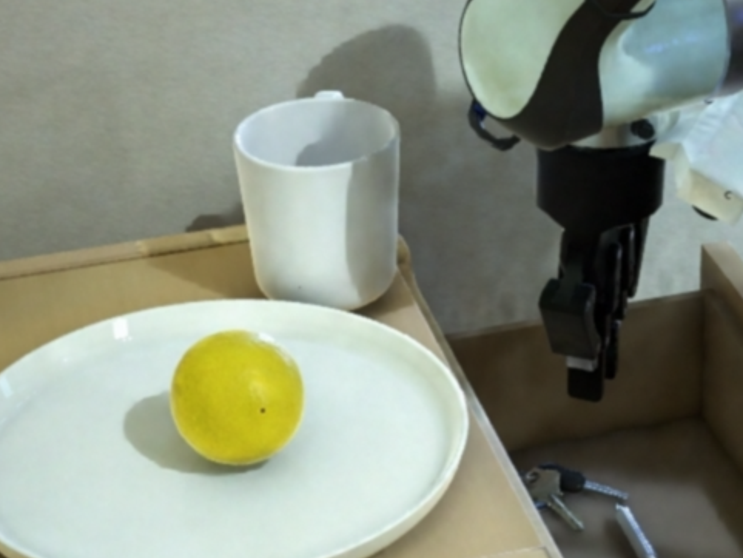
- required jaw opening for the yellow lemon at column 218, row 376: 0.07 m.
- distance from camera to the keys at column 552, row 495: 1.43 m.
